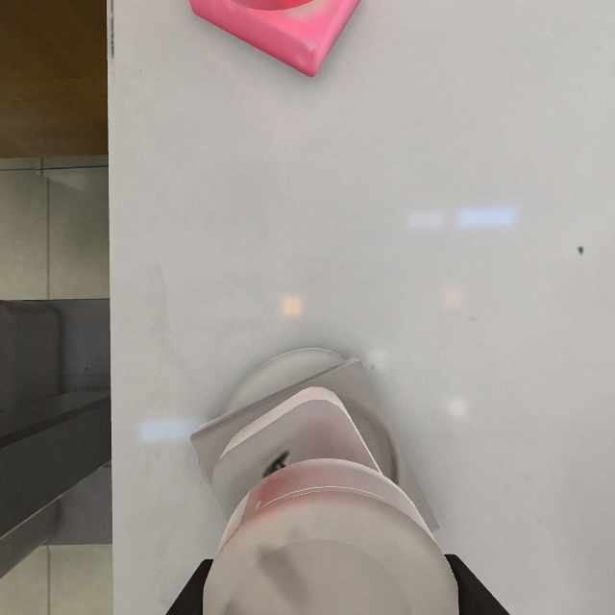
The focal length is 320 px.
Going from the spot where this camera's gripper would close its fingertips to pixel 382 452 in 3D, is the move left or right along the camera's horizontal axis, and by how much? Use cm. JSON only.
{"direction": "right", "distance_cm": 2.6}

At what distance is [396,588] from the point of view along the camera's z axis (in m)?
0.080

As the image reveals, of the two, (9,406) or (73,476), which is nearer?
(73,476)

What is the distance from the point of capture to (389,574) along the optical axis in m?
0.080

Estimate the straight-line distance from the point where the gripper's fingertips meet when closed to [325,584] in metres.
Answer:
0.010

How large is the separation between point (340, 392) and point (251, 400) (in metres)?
0.042

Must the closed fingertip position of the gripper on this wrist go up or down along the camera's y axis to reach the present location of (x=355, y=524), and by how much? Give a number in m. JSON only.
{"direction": "up", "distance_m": 0.021}

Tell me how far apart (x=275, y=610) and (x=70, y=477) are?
56.6cm

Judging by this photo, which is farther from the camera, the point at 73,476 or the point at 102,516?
the point at 102,516

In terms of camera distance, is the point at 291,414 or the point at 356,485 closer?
the point at 356,485

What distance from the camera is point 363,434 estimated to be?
0.444 feet

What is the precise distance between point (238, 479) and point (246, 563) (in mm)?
33

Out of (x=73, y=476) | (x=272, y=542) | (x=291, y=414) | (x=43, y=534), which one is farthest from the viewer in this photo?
(x=43, y=534)

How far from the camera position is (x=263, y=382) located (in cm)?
14.5

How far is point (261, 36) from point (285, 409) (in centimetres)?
16.5

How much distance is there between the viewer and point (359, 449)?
110 mm

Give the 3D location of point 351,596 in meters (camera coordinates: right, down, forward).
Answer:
(0.011, 0.072, 0.079)

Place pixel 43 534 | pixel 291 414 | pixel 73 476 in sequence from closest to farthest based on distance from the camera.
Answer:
1. pixel 291 414
2. pixel 73 476
3. pixel 43 534

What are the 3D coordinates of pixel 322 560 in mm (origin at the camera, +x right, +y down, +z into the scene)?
(4, 63, 80)

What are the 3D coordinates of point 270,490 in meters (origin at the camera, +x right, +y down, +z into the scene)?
(-0.010, 0.050, 0.086)

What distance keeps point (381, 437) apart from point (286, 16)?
185mm

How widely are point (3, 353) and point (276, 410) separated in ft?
2.162

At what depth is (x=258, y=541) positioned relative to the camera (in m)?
0.078

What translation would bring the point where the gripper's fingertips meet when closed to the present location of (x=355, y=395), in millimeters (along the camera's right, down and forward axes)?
(14, -37, 44)

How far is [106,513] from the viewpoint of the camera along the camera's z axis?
25.42 inches

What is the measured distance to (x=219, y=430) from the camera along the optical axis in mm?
132

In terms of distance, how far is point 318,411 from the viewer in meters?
0.111
